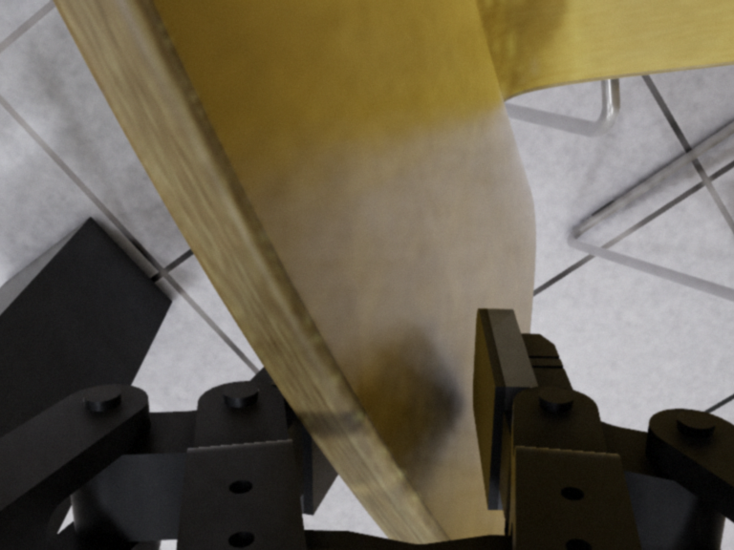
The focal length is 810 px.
how about the spot at (641, 218), is it farther than 200 centimetres from the camera -> no
Depth estimate for the spot at (720, 476), please. Round it. Say it as you would aloud. -> ten centimetres
The spot at (87, 454) is it farther from camera than the spot at (65, 338)? -> no
Could you tell me how far apart the spot at (87, 454) and the spot at (245, 54) really are? Round it. Say it as you would aloud. -> five centimetres
For this image, determine the depth of the spot at (269, 38). Round it. Say it as you would aloud. -> ten centimetres
Is the spot at (357, 475) at less than 5 centimetres from the camera? -> no
